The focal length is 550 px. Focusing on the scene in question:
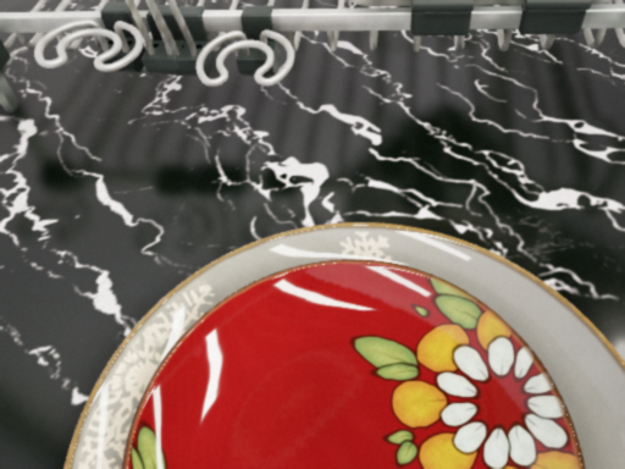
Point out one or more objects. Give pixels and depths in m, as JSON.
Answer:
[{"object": "silver metal dish rack", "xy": [176, 28], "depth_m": 0.315}]

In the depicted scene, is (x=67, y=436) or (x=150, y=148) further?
(x=150, y=148)

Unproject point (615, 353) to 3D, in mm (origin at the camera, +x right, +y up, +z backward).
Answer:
(116, -46, -211)

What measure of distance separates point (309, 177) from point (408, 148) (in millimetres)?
62

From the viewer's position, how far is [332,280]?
0.795 feet

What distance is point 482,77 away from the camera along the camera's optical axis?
0.366 m

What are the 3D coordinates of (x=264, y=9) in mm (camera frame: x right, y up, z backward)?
(-27, 125, -306)

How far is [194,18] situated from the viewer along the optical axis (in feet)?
1.015

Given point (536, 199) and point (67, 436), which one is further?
point (536, 199)

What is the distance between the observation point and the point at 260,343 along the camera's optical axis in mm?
233

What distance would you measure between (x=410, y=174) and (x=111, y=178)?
17.9cm

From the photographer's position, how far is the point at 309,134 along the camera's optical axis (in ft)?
1.131

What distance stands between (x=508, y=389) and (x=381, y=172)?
0.148m

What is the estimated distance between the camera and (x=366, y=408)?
21.5 centimetres

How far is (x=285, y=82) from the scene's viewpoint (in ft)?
1.251

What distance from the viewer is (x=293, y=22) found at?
12.03 inches

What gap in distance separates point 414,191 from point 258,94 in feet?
0.446

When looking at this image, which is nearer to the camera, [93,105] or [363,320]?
[363,320]
